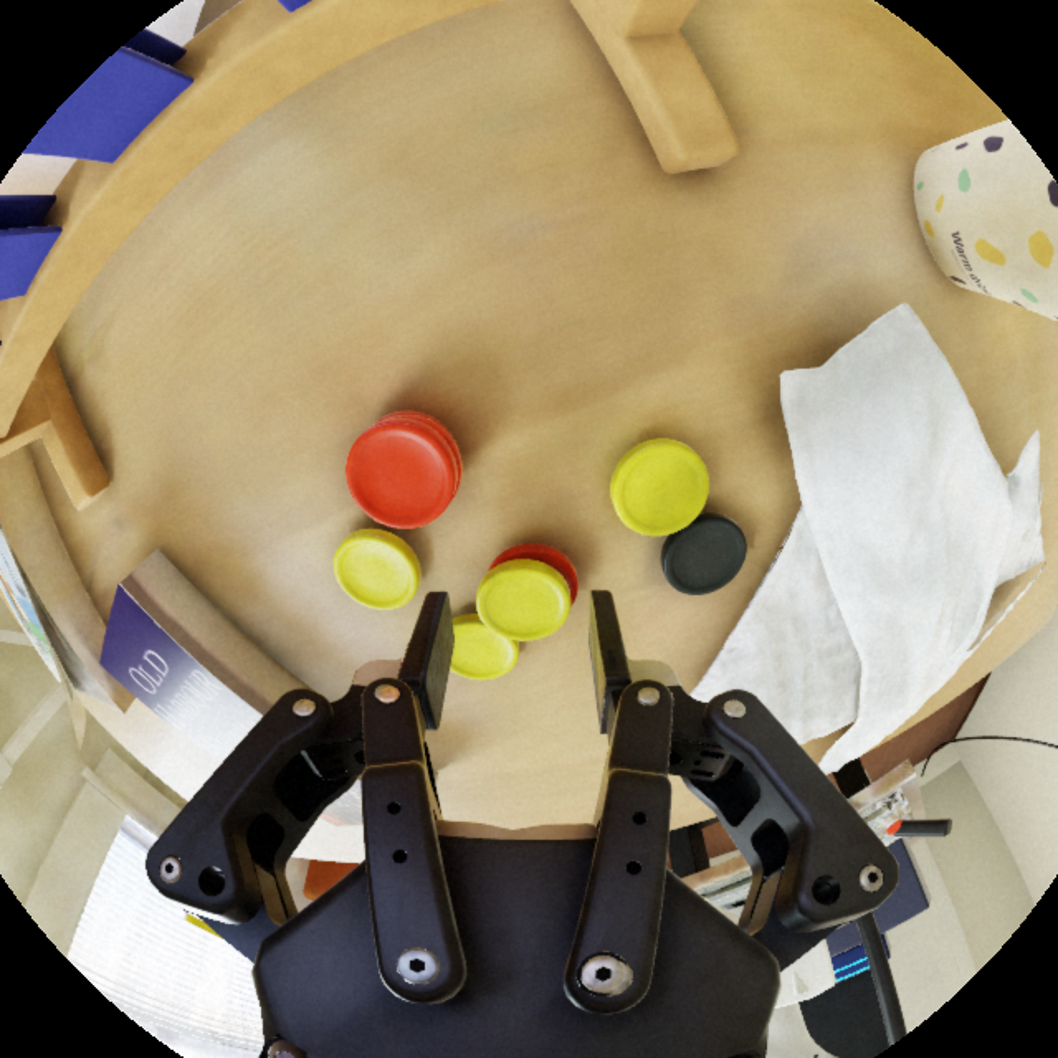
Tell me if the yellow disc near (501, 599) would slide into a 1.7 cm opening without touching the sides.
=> nope
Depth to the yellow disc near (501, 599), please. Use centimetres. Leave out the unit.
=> 14.2
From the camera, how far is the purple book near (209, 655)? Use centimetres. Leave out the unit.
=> 14.5
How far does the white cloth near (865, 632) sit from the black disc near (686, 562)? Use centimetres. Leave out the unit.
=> 9.2
